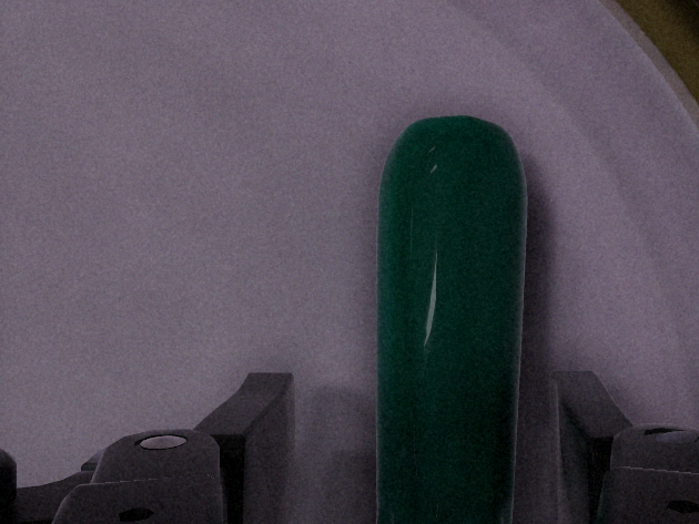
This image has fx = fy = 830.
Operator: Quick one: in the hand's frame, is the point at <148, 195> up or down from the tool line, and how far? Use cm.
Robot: up by 3.9
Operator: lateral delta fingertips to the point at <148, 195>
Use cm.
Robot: left by 5.3
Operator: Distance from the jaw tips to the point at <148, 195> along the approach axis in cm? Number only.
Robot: 2.6
